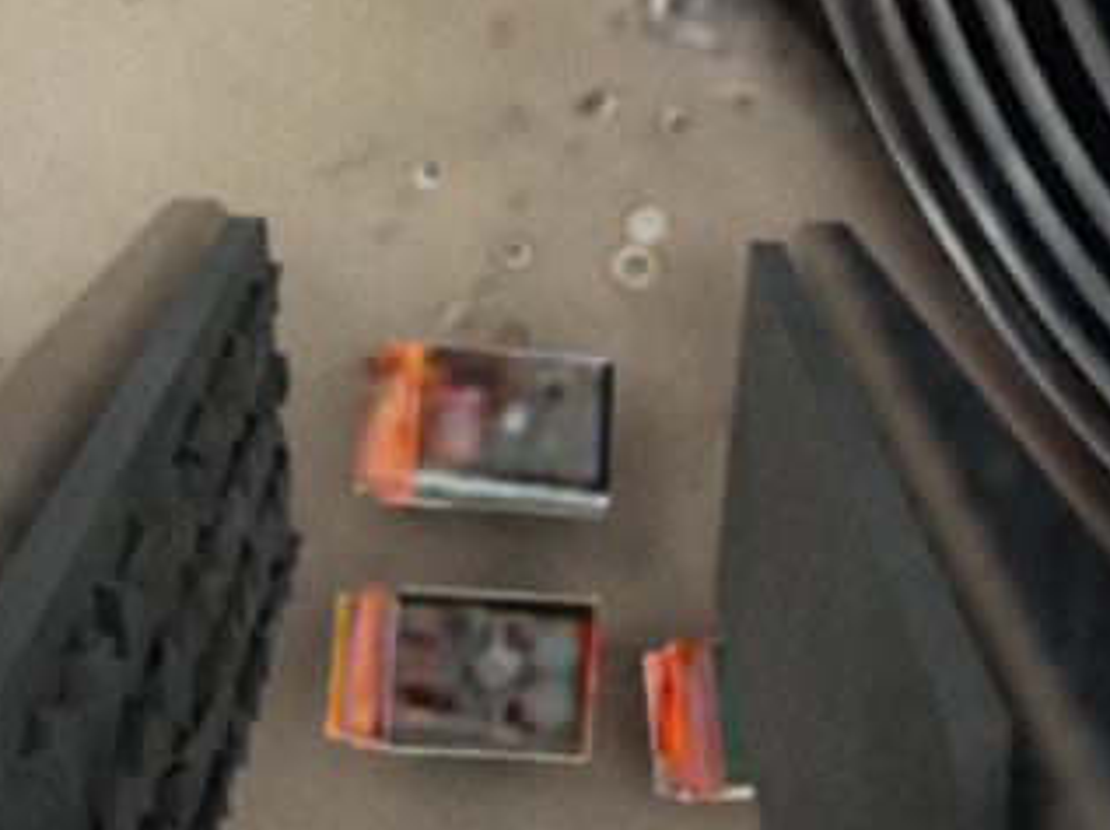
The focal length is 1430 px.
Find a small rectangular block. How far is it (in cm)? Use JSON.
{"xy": [421, 674], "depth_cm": 10.5}
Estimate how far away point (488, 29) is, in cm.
12.3
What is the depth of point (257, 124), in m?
0.119
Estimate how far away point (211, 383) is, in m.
0.069
